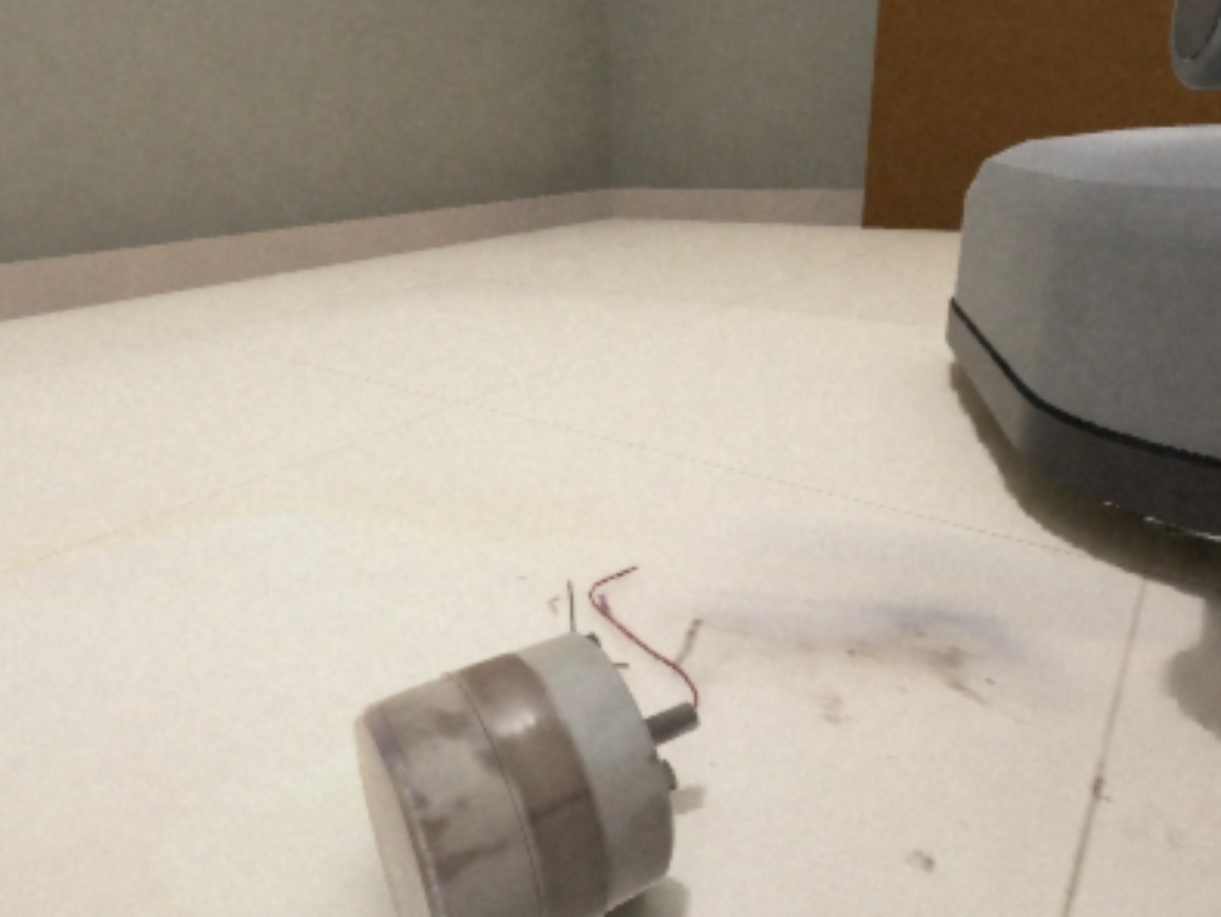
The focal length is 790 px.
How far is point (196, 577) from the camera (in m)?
0.549
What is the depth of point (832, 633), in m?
0.458
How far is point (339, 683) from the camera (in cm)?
43.5
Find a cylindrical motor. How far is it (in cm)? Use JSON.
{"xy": [528, 834], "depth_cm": 24.4}
